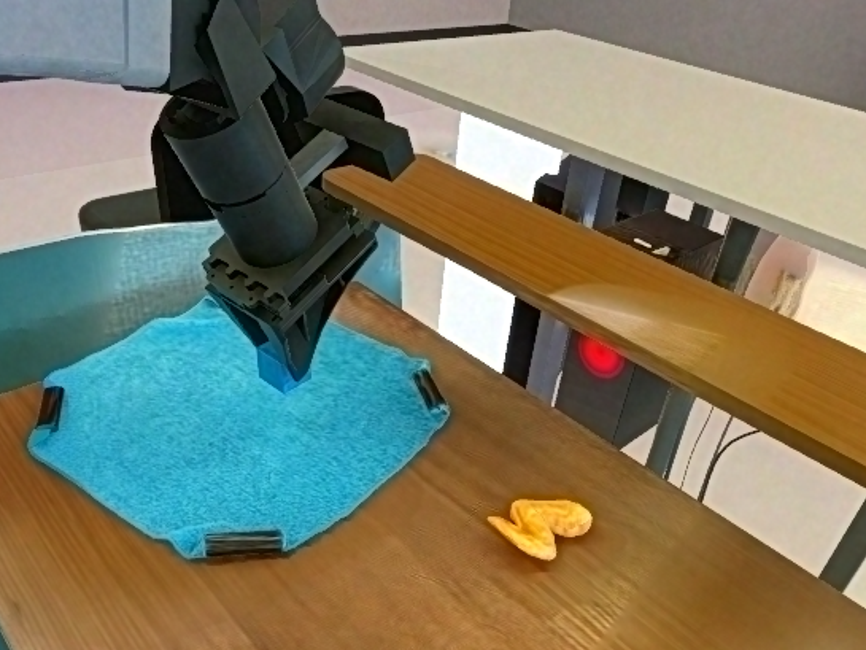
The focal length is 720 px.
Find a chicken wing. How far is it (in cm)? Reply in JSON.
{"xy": [536, 541], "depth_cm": 48.0}
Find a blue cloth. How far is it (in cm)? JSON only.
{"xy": [156, 398], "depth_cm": 59.1}
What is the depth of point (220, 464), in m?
0.535
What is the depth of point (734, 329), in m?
0.521
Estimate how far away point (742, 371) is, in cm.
47.6
